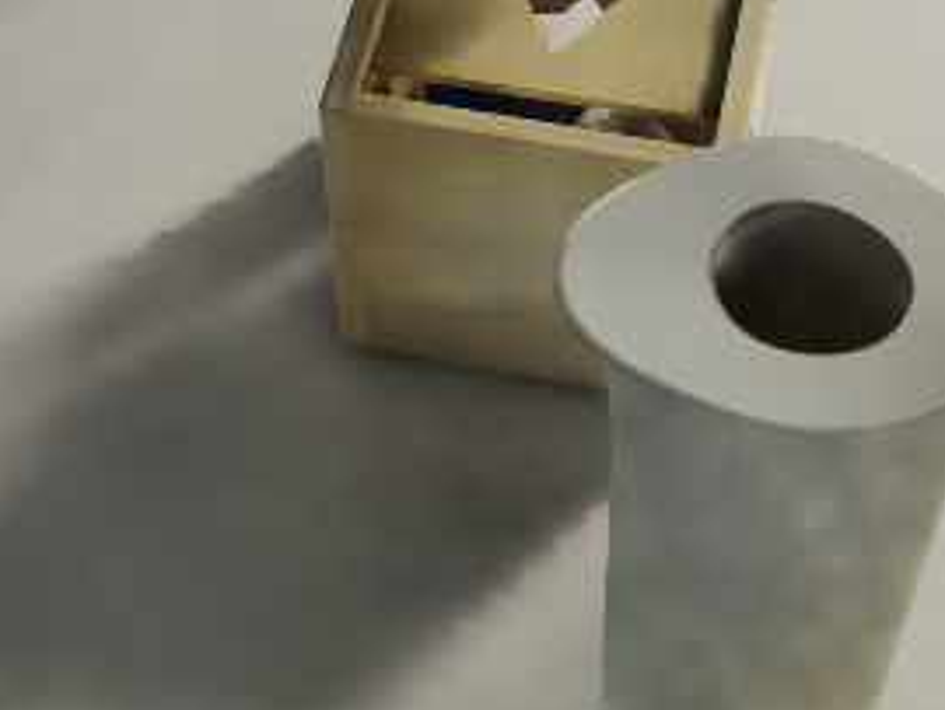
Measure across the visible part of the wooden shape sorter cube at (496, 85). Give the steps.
Real size: about 14.3 cm
Endpoints: (332, 61), (759, 126)
Size in the image = sqrt((759 - 332)^2 + (126 - 61)^2) = 432 px
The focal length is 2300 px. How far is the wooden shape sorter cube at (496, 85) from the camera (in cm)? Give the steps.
Distance = focal length * real size / size in the image = 2300 * 14.3 / 432 = 76.1 cm
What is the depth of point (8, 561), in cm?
81.0
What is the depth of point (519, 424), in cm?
84.2
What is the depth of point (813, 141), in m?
0.570
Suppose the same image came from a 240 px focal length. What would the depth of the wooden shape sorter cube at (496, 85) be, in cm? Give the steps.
Distance = focal length * real size / size in the image = 240 * 14.3 / 432 = 7.9 cm
